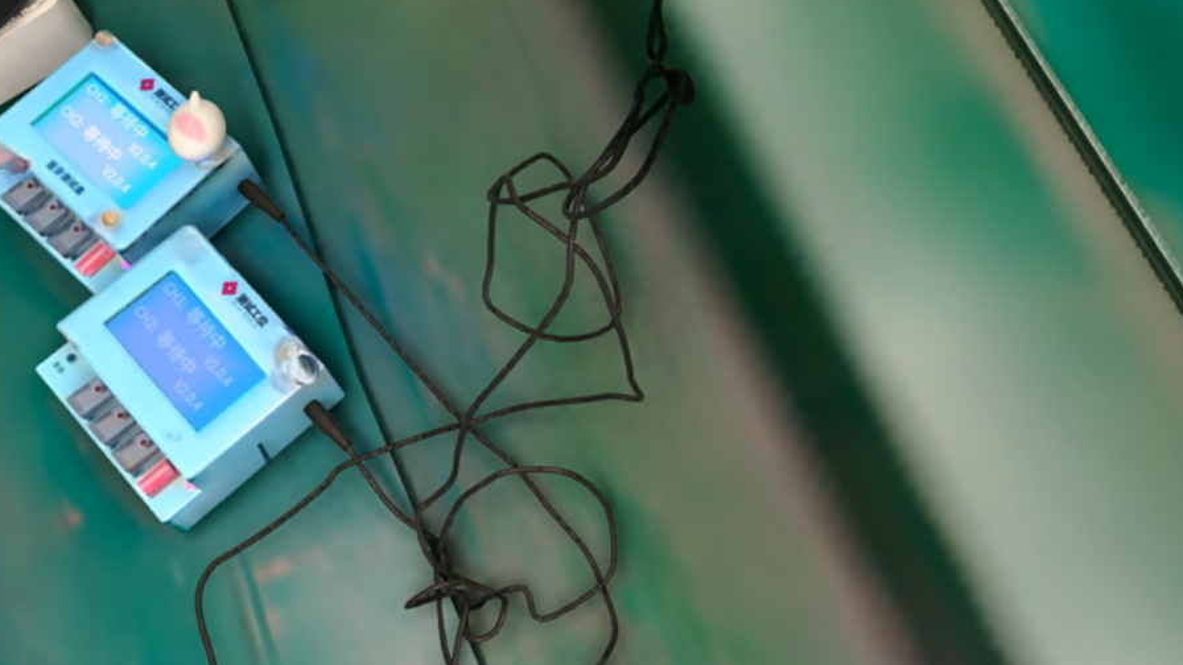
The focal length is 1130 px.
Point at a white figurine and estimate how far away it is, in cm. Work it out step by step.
Location: (193, 129)
Edge pixels: (175, 154), (217, 107)
Span in the image = sqrt((217 - 175)**2 + (154 - 107)**2) = 63 px
Actual span ~ 2.9 cm
Depth = focal length * actual span / span in the image = 1130 * 2.9 / 63 = 52.0 cm
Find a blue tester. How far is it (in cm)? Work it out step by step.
Location: (145, 352)
Edge pixels: (109, 283), (262, 467)
Span in the image = sqrt((262 - 109)**2 + (467 - 283)**2) = 239 px
Actual span ~ 10.9 cm
Depth = focal length * actual span / span in the image = 1130 * 10.9 / 239 = 51.5 cm
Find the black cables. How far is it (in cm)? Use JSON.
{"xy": [597, 176], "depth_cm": 41.3}
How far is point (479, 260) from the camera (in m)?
0.592
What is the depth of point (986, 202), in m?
0.601
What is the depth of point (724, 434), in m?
0.559
